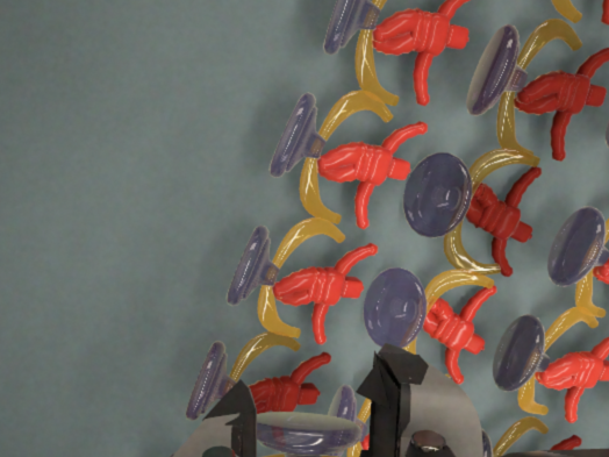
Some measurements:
- pixel (143, 454) depth estimate: 11.7 inches
- pixel (107, 118) range from camera: 10.3 inches
- pixel (210, 281) distance from viewpoint: 11.0 inches
- pixel (136, 54) distance from viewpoint: 10.1 inches
- pixel (188, 315) depth value: 11.1 inches
